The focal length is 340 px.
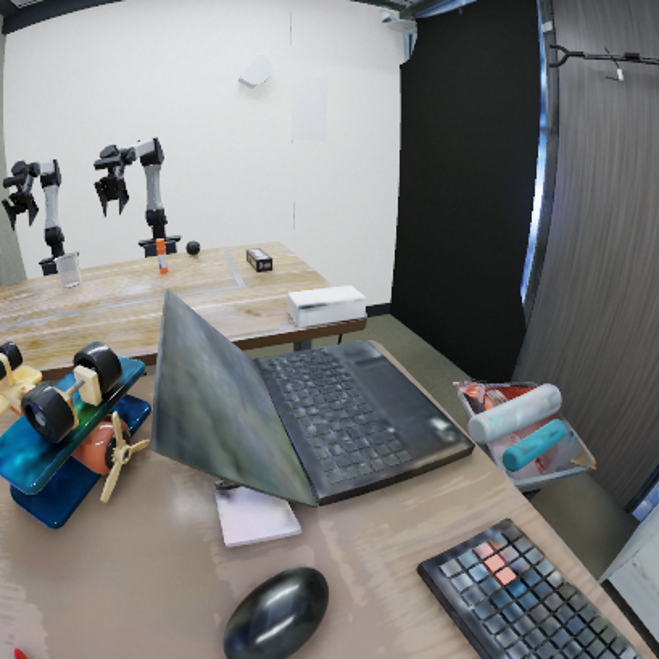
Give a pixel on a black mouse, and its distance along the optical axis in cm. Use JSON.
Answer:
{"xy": [253, 632], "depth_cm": 18.5}

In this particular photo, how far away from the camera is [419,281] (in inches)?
92.49

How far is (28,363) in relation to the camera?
468mm

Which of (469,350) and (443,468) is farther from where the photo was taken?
(469,350)

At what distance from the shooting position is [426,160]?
1.99 metres

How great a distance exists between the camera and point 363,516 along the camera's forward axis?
1.085ft

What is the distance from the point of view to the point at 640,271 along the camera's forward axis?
3.122ft

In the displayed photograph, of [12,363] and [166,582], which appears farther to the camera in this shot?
[12,363]

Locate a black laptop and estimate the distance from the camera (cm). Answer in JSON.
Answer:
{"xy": [331, 398], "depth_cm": 48.3}

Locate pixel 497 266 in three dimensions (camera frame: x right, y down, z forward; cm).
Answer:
(90.3, -33.0, 167.4)

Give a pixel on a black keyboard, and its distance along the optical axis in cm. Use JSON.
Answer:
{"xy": [489, 574], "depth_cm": 23.8}

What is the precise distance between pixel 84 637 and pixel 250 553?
0.632 ft

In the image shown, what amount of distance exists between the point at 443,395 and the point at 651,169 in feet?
5.05

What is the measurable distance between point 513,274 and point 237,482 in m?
1.72

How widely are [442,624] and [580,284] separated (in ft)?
4.97

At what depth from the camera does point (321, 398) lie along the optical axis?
0.48 m

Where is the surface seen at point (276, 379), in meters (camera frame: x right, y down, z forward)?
(-0.082, 0.077, 0.522)

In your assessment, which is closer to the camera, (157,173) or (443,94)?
(157,173)

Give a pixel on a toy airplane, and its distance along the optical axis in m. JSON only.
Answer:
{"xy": [45, 468], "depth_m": 0.237}

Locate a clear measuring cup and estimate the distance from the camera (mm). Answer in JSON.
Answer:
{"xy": [63, 263], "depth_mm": 776}

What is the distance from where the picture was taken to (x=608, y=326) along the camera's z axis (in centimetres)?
113.6

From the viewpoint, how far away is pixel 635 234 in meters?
0.94
